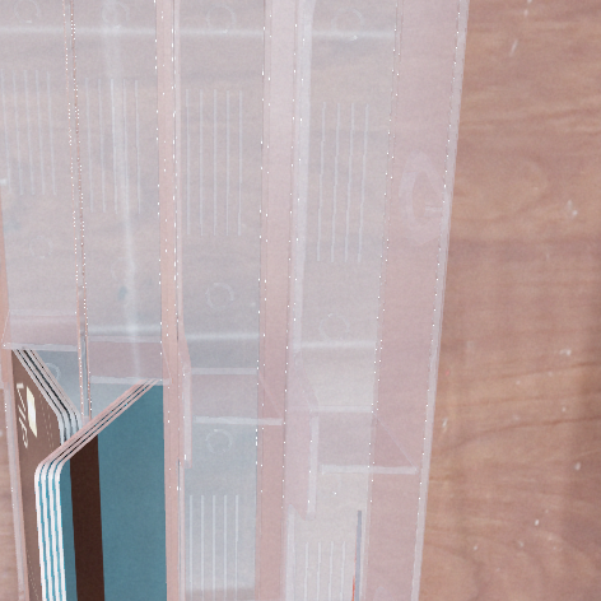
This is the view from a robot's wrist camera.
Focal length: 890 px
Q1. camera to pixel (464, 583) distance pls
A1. 29cm

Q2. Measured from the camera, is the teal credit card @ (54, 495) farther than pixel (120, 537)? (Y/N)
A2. N

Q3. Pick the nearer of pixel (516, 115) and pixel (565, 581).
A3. Pixel (516, 115)

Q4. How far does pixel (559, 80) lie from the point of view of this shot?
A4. 24cm

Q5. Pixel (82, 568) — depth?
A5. 20cm

